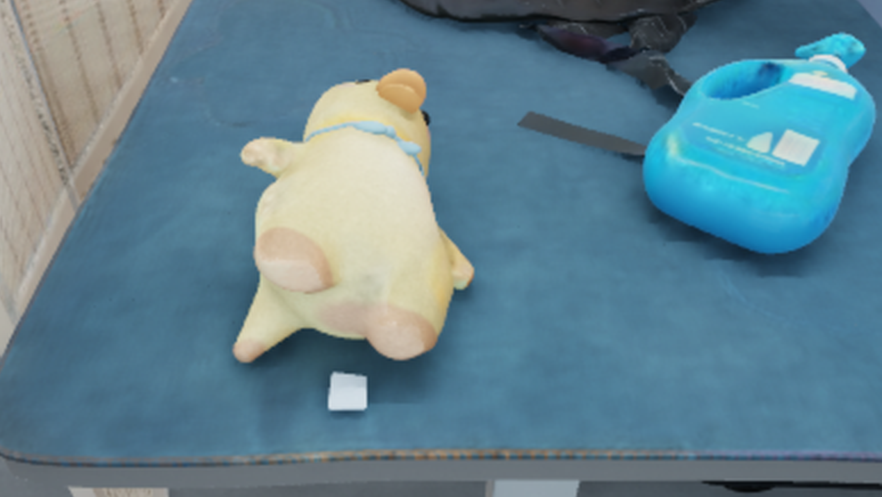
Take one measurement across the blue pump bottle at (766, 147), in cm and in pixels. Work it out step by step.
Actual size: about 12.8 cm
Endpoints: (678, 109), (845, 182)
Size in the image = sqrt((845 - 678)^2 + (182 - 109)^2) = 182 px
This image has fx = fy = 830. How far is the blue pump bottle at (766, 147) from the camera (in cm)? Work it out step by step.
Distance from the camera = focal length * actual size / size in the image = 830 * 12.8 / 182 = 58.4 cm
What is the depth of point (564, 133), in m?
0.682
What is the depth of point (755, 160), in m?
0.565
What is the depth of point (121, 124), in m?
1.087
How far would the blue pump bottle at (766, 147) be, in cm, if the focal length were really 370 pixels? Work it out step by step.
Distance from the camera = focal length * actual size / size in the image = 370 * 12.8 / 182 = 26.0 cm
